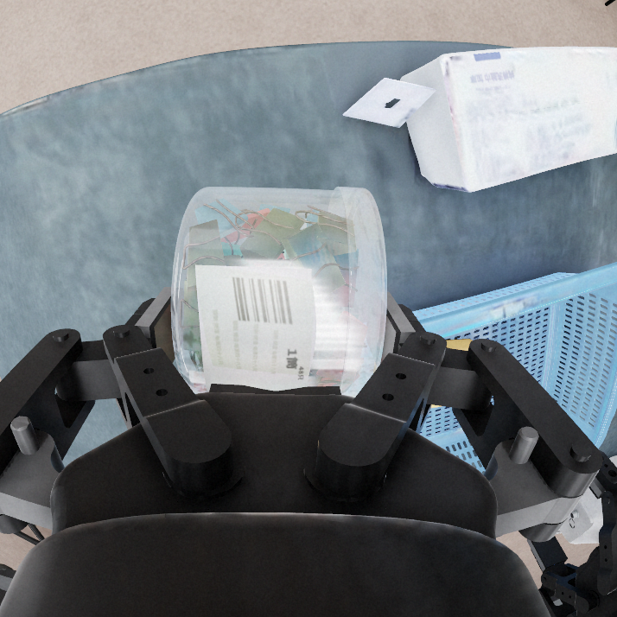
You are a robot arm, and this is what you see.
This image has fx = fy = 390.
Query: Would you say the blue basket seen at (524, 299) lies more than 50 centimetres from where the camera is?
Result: no
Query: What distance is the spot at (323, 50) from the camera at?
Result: about 27.5 centimetres
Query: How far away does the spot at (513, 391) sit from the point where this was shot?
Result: about 8.8 centimetres
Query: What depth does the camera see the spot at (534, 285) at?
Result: about 34.1 centimetres
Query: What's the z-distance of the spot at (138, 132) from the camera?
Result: about 29.2 centimetres
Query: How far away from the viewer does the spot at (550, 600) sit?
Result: about 20.3 centimetres
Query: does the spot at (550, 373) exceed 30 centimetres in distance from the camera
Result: yes
